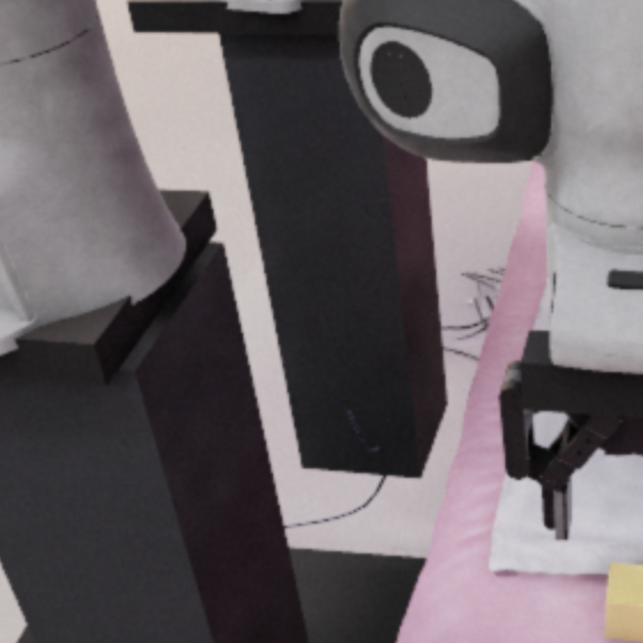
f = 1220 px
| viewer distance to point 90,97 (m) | 0.66 |
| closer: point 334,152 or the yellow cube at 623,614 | yellow cube at 623,614 |
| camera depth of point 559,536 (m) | 0.65 |
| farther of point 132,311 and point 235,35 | point 235,35 |
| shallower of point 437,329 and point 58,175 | point 58,175 |
